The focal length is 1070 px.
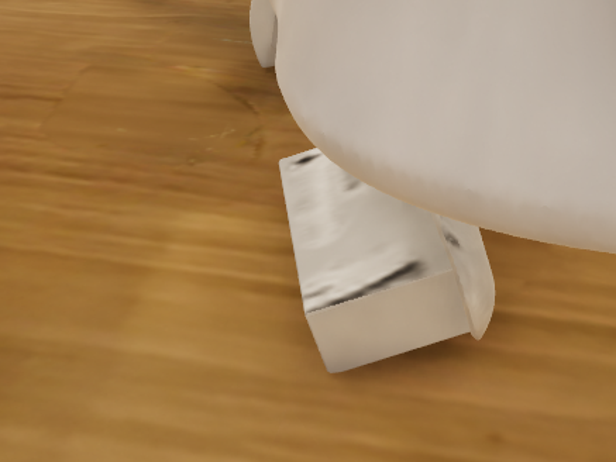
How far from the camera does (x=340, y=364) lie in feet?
0.55

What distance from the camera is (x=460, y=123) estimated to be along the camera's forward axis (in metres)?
0.10

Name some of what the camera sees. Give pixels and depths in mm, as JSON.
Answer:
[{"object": "white controller", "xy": [580, 117], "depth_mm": 101}]

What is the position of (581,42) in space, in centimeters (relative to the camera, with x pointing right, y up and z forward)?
(2.6, 1.8, 10.3)

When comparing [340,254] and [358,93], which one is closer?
[358,93]

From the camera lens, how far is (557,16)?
0.10 meters

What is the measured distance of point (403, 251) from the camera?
167mm

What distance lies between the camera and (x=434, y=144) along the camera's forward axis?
0.10m

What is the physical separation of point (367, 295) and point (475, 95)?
62mm

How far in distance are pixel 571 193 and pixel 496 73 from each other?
0.01 metres

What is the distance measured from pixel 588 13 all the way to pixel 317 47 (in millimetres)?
30

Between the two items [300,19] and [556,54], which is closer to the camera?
[556,54]

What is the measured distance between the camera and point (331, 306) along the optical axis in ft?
0.53

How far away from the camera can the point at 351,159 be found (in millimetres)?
111

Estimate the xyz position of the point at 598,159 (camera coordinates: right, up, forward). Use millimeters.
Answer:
(27, 7, 100)

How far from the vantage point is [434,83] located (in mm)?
106
